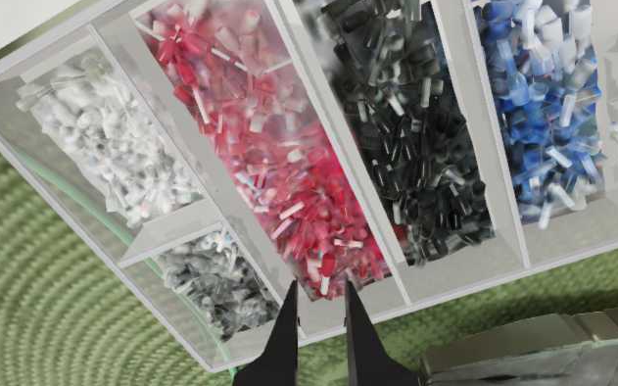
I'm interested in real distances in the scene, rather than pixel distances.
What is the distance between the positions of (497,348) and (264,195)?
0.310 feet

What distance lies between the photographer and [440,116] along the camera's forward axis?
0.095 meters

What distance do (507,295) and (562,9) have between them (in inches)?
4.00

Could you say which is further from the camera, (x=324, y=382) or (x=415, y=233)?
(x=324, y=382)

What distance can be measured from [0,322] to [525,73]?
209mm

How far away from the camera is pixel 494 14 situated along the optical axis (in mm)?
84

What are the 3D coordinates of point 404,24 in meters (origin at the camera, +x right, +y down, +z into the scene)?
(0.022, -0.039, 0.088)

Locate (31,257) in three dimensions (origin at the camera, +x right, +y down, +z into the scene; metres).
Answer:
(-0.101, 0.023, 0.136)

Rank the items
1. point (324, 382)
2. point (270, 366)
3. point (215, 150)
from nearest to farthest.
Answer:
point (270, 366) → point (215, 150) → point (324, 382)

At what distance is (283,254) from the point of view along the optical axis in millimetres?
113

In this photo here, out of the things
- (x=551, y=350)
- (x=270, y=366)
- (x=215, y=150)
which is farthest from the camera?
(x=551, y=350)

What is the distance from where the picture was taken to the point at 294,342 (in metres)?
0.085

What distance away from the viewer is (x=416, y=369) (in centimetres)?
16.8

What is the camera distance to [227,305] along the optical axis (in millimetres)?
130

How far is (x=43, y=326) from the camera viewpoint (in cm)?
15.4

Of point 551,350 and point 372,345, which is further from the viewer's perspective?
point 551,350

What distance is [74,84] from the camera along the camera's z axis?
0.093m

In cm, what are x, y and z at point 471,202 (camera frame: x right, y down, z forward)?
(4.9, 0.3, 11.3)

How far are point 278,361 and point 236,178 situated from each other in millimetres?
51

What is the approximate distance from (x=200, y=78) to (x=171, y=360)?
5.07 inches

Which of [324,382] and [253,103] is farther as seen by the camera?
[324,382]

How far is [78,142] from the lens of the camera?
10.1cm

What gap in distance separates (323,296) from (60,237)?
3.74 inches
